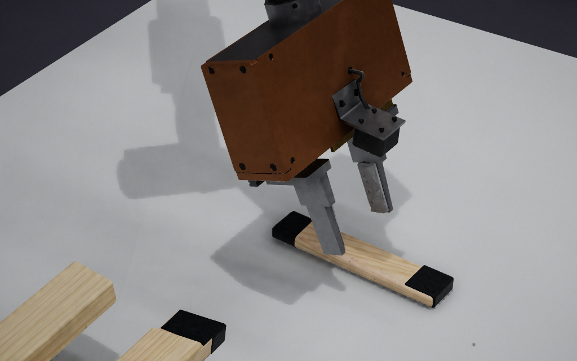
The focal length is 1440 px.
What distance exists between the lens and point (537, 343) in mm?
972

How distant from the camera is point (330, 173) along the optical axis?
3.719ft

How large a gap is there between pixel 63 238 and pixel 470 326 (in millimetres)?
304

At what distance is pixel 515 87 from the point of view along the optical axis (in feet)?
4.09

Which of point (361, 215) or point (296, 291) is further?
point (361, 215)

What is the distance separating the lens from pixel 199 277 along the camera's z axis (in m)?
1.02

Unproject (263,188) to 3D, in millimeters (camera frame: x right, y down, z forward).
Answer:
(-19, 6, 1116)

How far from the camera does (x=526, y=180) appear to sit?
113.0 centimetres

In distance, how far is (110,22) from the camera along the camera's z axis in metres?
2.88

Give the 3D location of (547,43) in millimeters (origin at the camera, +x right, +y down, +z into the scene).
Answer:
(512, -271, 2844)

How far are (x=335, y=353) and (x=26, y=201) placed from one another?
286 millimetres

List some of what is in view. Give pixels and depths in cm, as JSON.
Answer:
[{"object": "wooden crossbar", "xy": [359, 262], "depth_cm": 102.4}, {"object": "wooden leg", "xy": [78, 304], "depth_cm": 88.9}]

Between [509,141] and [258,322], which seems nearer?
[258,322]

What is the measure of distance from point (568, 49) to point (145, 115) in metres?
1.77

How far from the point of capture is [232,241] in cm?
105.9

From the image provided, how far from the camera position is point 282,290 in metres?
1.01

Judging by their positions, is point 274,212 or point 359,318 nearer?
point 359,318

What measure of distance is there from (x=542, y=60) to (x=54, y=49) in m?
1.66
